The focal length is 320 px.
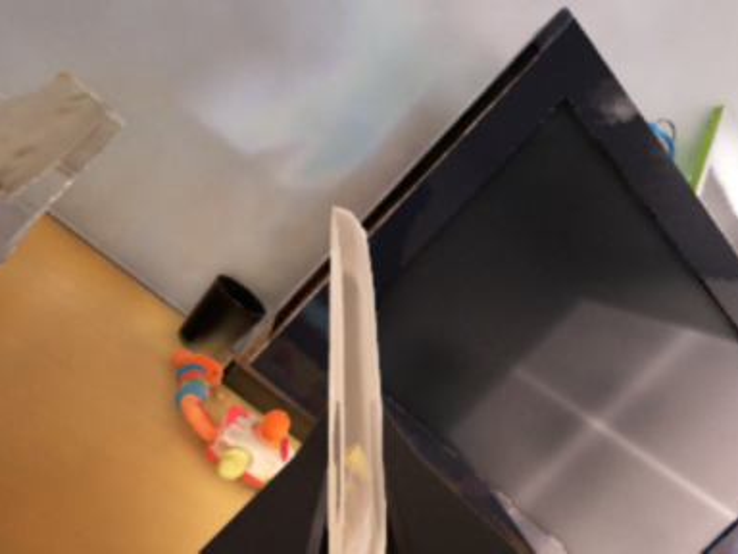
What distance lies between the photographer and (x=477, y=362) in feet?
1.44

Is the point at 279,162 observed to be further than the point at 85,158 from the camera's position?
Yes

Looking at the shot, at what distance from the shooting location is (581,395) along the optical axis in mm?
485

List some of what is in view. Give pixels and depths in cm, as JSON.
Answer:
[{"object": "orange ring rattle", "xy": [200, 376], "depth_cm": 31.4}, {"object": "black cup", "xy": [210, 320], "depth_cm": 37.1}, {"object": "translucent plastic lid", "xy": [352, 453], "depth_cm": 6.4}]

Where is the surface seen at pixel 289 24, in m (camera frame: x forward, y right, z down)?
(0.397, -0.103, -0.316)

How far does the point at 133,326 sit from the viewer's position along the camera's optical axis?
1.086 feet

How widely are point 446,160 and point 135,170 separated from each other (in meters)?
0.38

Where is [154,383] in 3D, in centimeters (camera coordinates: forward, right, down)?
(29.1, -20.8, 10.3)

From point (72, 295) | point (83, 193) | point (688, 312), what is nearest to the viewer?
point (72, 295)

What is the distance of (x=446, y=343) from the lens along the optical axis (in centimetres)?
42.5

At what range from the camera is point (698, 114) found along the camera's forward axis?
577 mm

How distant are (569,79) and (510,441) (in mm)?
458

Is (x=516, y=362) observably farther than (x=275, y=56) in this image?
Yes

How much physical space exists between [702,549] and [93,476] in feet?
2.90

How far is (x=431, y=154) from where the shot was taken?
1.219ft

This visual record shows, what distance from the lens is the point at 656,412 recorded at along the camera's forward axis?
52.0cm

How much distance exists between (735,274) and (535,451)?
358 millimetres

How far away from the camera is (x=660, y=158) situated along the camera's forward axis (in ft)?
1.43
